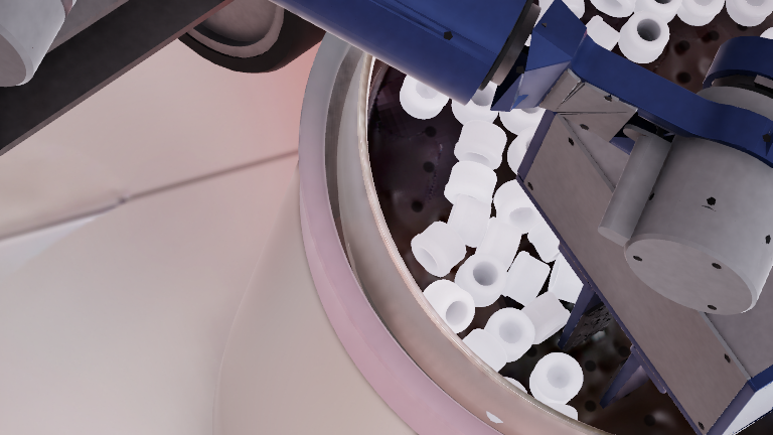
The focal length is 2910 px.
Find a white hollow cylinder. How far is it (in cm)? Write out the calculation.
Position in the image: (437, 241)
Endpoints: (423, 231), (454, 265)
Span in pixels = √((454 - 423)² + (265 - 231)²) = 46 px
True span ≈ 2.2 cm
Depth = focal length × true span / span in pixels = 2910 × 2.2 / 46 = 139.2 cm
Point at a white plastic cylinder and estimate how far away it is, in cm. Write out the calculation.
Position in the image: (476, 175)
Endpoints: (449, 179), (494, 190)
Span in pixels = √((494 - 449)² + (190 - 179)²) = 46 px
True span ≈ 2.3 cm
Depth = focal length × true span / span in pixels = 2910 × 2.3 / 46 = 145.5 cm
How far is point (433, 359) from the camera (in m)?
1.384
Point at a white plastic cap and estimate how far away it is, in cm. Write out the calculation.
Position in the image: (545, 382)
Endpoints: (529, 378), (582, 378)
Span in pixels = 582 - 529 = 53 px
True span ≈ 2.6 cm
Depth = focal length × true span / span in pixels = 2910 × 2.6 / 53 = 142.8 cm
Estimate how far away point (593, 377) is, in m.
1.422
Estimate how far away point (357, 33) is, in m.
1.088
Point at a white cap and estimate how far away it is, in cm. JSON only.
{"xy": [640, 34], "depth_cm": 149.0}
